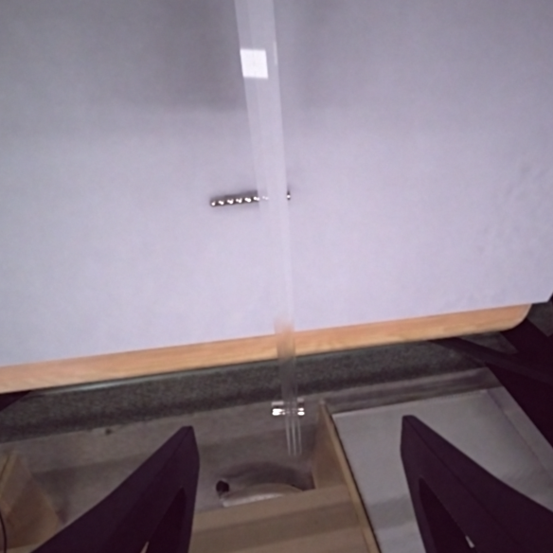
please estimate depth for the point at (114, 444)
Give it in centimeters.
About 148 cm from the camera.
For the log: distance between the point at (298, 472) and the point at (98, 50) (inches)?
approx 77 in
